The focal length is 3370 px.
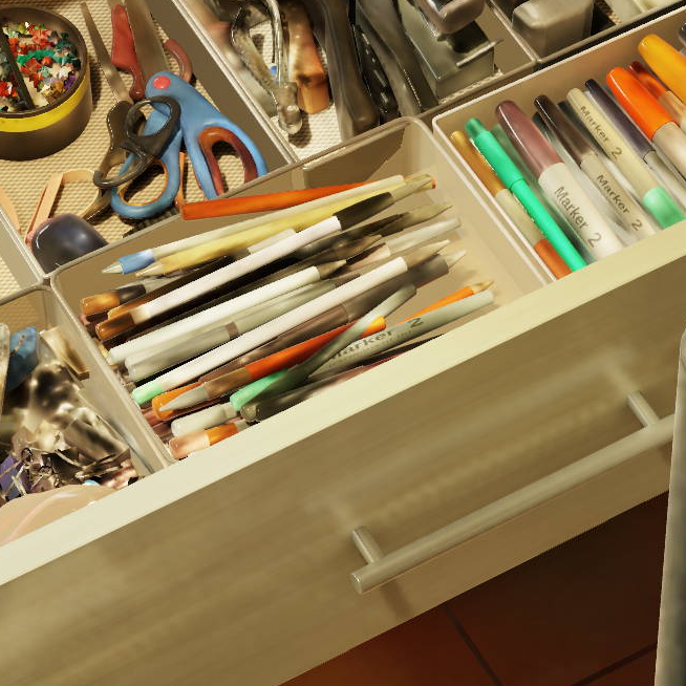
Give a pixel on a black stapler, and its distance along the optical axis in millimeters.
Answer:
(383,52), 1920 millimeters

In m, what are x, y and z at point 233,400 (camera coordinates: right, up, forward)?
(-0.057, -0.030, 1.762)

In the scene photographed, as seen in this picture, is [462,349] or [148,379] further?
[148,379]

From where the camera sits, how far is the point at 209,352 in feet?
5.868

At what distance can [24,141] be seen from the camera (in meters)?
1.900

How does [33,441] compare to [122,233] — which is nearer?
[33,441]

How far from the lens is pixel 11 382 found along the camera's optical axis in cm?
179.1

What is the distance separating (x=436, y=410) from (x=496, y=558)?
16.2 centimetres

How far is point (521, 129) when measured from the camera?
6.091ft

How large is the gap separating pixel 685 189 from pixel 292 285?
0.225 m

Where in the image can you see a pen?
(338, 343)

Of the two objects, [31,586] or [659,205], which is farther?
[659,205]

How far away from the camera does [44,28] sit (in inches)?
76.21

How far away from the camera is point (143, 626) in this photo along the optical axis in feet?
5.401

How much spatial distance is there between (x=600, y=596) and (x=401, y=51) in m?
0.789

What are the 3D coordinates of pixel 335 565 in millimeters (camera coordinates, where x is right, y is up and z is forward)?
(-4, -112, 1699)

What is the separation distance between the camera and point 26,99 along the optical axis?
6.196 ft

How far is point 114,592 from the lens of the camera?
161.1 centimetres

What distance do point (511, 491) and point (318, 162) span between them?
0.759 feet
